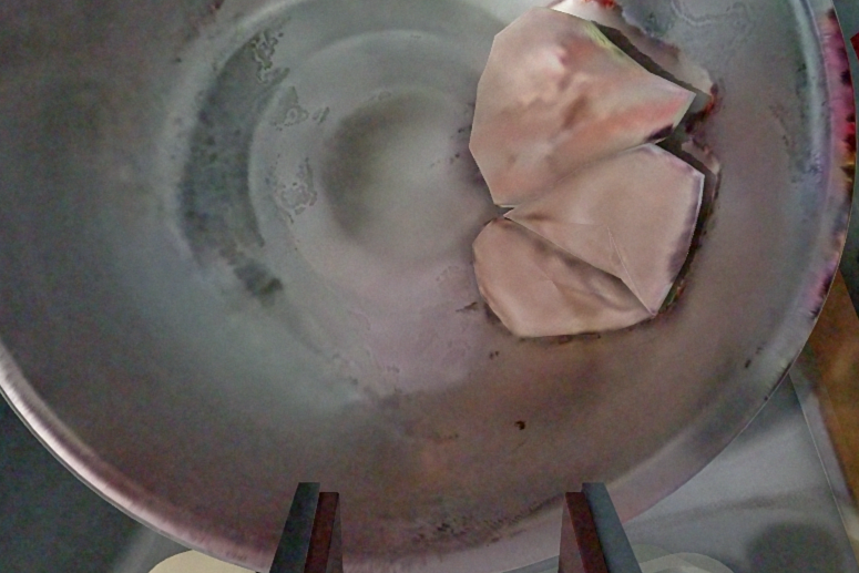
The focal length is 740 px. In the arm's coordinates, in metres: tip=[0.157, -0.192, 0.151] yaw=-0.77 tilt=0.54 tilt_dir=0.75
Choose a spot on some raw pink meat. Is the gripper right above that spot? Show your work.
Raw pink meat: at (551, 295)
Going straight down, the gripper lands at: (423, 441)
Gap right in the image ≈ 0.055 m
Gap up in the image ≈ 0.060 m
Image right, in the arm's axes = (cos(yaw), sin(yaw)) = (cos(-0.77), sin(-0.77)) = (0.718, -0.696)
Image up, in the arm's axes = (-sin(yaw), cos(yaw)) = (0.696, 0.718)
Move = gap right × image right + gap up × image up = 0.055 × (0.718, -0.696) + 0.060 × (0.696, 0.718) = (0.081, 0.005) m
Goal = tip + move = (0.157, -0.192) + (0.081, 0.005) = (0.238, -0.187) m
Distance to move = √(0.081² + 0.005²) = 0.081 m
Lined up (within 0.02 m)? 0.081 ≥ 0.02, so no
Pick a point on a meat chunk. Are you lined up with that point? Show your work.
Meat chunk: at (520, 140)
Going straight down, the gripper lands at: (423, 441)
Gap right in the image ≈ 0.039 m
Gap up in the image ≈ 0.122 m
Image right, in the arm's axes = (cos(yaw), sin(yaw)) = (cos(-0.77), sin(-0.77)) = (0.718, -0.696)
Image up, in the arm's axes = (-sin(yaw), cos(yaw)) = (0.696, 0.718)
Move = gap right × image right + gap up × image up = 0.039 × (0.718, -0.696) + 0.122 × (0.696, 0.718) = (0.113, 0.060) m
Goal = tip + move = (0.157, -0.192) + (0.113, 0.060) = (0.270, -0.132) m
Distance to move = √(0.113² + 0.060²) = 0.128 m
Lined up (within 0.02 m)? 0.128 ≥ 0.02, so no
